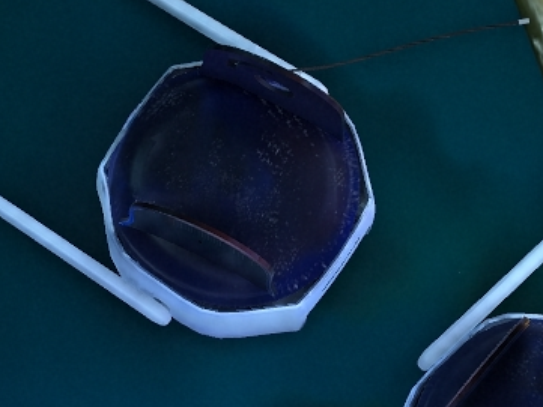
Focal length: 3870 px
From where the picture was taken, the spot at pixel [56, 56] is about 184 centimeters away.
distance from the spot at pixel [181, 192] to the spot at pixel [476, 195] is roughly 16 centimeters
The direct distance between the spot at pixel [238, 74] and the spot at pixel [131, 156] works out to 6 centimeters.
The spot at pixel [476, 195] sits 183 centimeters from the camera.
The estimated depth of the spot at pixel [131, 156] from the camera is 176 centimeters.
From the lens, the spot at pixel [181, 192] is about 175 centimeters away.
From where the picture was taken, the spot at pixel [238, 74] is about 174 centimeters away.
